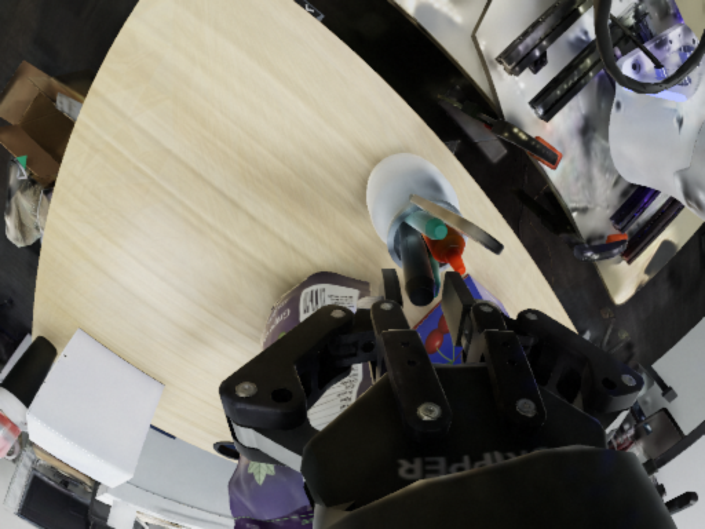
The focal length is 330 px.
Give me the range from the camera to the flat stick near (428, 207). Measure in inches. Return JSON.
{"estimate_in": 6.2}
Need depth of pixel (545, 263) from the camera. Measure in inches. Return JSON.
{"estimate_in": 54.7}
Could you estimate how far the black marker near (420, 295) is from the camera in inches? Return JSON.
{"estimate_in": 6.7}
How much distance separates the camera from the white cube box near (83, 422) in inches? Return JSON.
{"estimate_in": 11.7}
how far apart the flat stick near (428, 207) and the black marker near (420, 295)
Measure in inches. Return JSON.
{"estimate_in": 1.8}
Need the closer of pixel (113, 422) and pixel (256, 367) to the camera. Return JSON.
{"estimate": "pixel (256, 367)"}
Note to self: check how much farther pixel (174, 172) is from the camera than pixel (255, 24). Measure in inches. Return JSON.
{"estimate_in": 2.5}
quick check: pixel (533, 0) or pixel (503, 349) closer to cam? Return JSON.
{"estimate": "pixel (503, 349)"}
